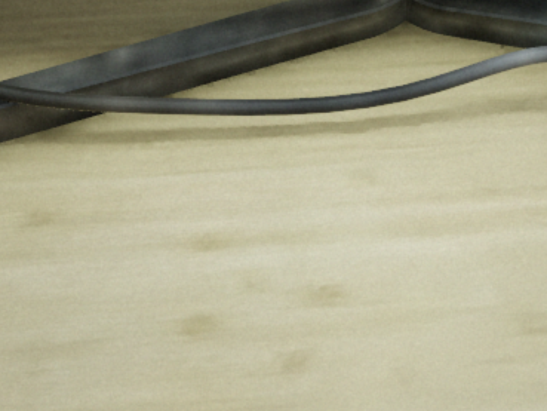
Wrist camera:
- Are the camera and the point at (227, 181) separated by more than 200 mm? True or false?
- true
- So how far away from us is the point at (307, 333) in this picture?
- 303 mm
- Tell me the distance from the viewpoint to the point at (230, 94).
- 368 mm
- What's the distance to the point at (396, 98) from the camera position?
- 340 mm
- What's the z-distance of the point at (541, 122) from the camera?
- 347 mm
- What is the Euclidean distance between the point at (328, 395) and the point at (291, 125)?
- 109 mm
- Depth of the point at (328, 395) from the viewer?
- 289 mm
